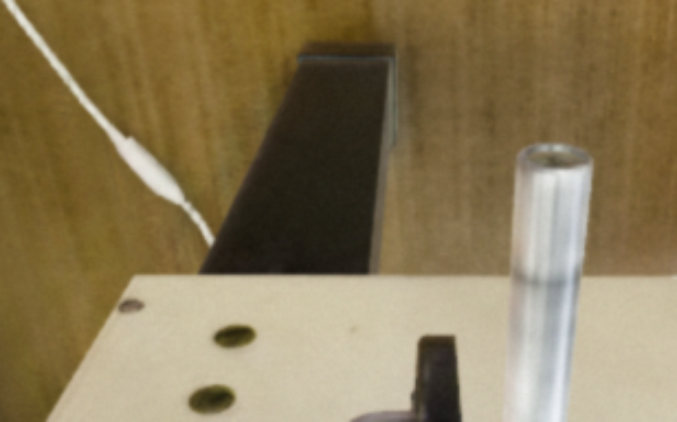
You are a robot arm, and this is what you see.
* **lens-to-foosball rod at pixel (559, 223) distance:** 171 millimeters.
* **lens-to-spot at (376, 295) distance:** 469 millimeters.
* **lens-to-spot at (201, 392) distance:** 396 millimeters.
* **lens-to-spot at (209, 124) distance:** 1072 millimeters.
